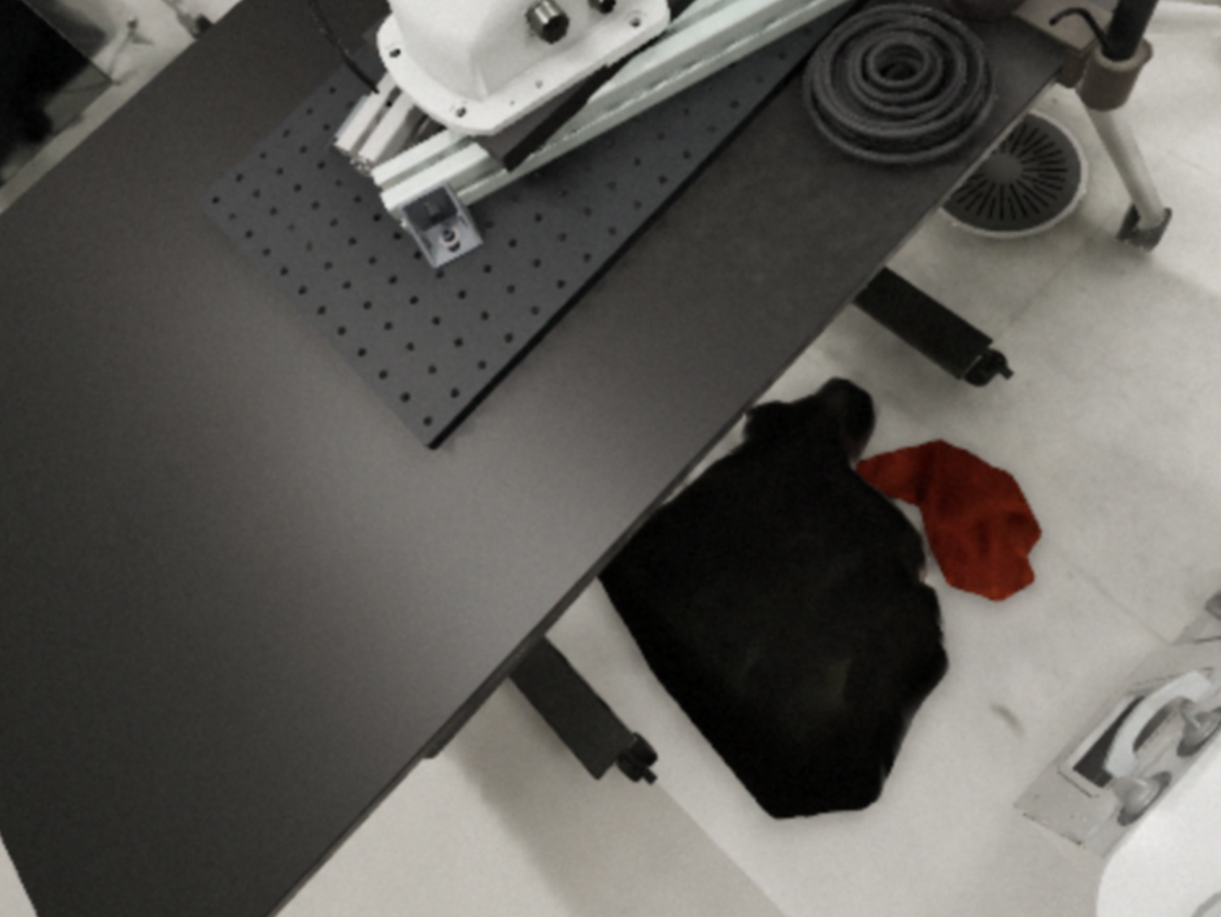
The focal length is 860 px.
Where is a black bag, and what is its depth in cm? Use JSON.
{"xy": [754, 601], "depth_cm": 116.0}
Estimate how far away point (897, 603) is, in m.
1.109
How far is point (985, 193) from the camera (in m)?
1.388
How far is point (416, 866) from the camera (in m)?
1.191
